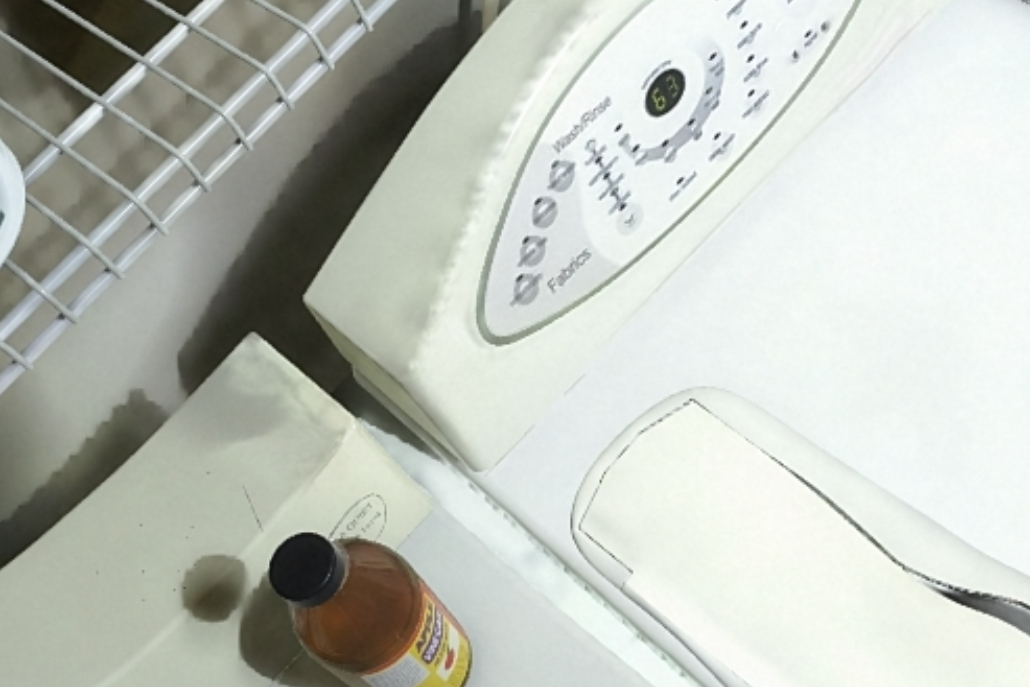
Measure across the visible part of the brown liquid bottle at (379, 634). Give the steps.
Physical size: about 6.3 cm
Endpoints: (346, 683), (419, 578)
Size in the image = sqrt((419 - 346)^2 + (683 - 578)^2) = 128 px
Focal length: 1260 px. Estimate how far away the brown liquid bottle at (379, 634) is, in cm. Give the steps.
Distance from the camera = focal length * physical size / size in the image = 1260 * 6.3 / 128 = 62.0 cm
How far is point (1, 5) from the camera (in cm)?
77.5
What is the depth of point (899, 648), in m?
0.667
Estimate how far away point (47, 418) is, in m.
0.984
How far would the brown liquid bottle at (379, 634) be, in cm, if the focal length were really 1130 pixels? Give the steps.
Distance from the camera = focal length * physical size / size in the image = 1130 * 6.3 / 128 = 55.6 cm
